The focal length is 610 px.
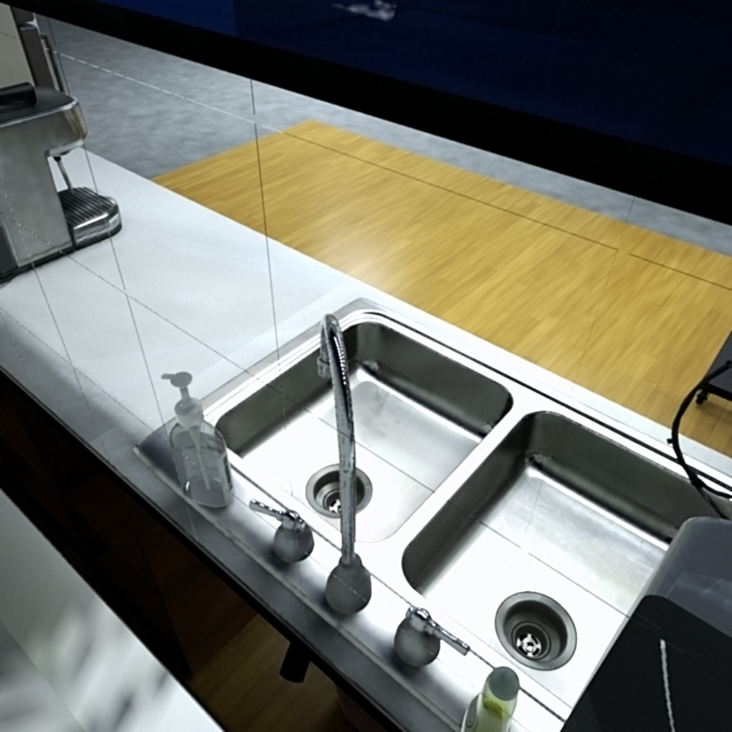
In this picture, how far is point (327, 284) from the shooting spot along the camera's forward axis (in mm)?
1296

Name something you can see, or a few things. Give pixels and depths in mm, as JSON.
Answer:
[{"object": "clear pump bottle", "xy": [185, 409], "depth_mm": 756}, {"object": "faucet spout", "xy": [334, 354], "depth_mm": 606}, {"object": "faucet handle", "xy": [258, 505], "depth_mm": 792}]

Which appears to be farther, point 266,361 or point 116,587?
point 116,587

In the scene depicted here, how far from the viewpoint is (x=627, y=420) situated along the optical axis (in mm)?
1007

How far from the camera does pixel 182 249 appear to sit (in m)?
1.40

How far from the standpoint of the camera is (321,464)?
3.593 feet

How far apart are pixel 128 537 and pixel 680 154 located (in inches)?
54.66

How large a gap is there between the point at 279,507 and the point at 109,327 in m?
0.56

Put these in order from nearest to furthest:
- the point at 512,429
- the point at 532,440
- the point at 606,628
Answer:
the point at 606,628, the point at 512,429, the point at 532,440

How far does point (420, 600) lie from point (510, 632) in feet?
0.73

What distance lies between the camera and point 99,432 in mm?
969

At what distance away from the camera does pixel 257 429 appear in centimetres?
109.7

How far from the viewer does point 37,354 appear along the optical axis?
1109mm

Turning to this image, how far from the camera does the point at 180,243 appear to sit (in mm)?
1417

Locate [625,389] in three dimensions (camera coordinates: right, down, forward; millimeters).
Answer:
(976, 88, 2314)

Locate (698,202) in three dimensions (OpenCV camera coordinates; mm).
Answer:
(110, -54, 203)

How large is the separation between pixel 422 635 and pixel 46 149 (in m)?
1.16

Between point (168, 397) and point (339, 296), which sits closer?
point (168, 397)
